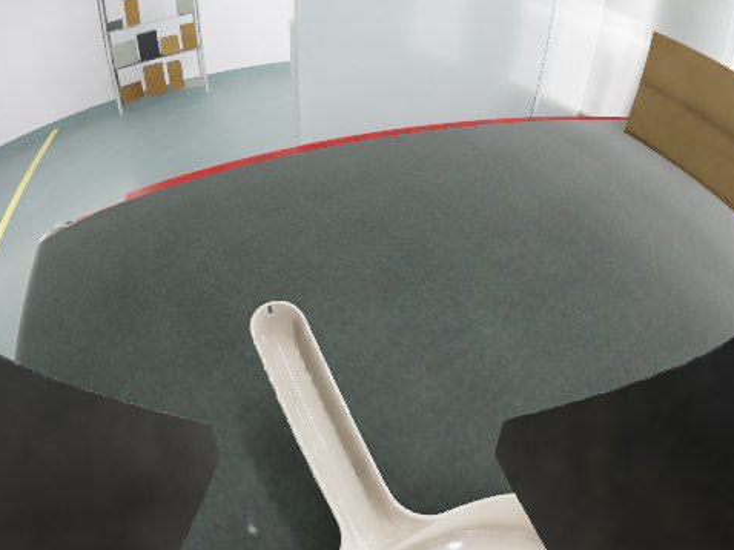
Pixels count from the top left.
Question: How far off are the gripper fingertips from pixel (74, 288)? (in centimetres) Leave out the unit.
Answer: 38.4

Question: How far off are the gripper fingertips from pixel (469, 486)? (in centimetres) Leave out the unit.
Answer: 17.3

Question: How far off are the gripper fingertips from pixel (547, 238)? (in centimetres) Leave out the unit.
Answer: 40.5

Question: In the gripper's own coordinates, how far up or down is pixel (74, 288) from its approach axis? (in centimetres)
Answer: down 3.6

